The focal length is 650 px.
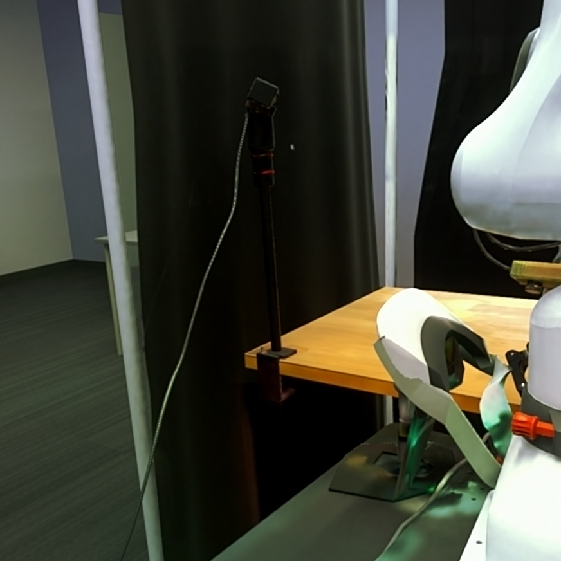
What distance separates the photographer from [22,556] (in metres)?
2.097

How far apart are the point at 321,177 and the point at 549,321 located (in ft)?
3.345

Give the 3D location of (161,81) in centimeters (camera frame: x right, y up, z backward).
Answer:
(-19.0, 31.7, -103.6)

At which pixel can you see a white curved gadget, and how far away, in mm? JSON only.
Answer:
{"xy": [424, 347], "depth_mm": 714}

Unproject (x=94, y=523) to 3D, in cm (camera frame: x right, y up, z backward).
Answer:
(-64.7, -84.7, -225.7)

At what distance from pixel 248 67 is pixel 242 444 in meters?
0.752

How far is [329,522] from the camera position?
73.4 centimetres

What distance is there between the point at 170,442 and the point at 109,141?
51.8 cm

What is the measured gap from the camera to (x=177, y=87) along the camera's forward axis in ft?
3.574

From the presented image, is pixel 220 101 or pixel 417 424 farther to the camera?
pixel 220 101

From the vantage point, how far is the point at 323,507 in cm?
76.5

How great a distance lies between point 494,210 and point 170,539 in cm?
83.3

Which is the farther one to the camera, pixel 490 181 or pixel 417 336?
pixel 417 336

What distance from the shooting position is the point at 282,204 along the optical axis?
1.389 meters

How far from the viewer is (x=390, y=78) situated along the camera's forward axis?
1.920 metres

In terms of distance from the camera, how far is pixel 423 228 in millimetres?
1925

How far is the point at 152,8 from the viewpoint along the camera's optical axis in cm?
100.9

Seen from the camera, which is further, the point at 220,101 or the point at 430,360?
the point at 220,101
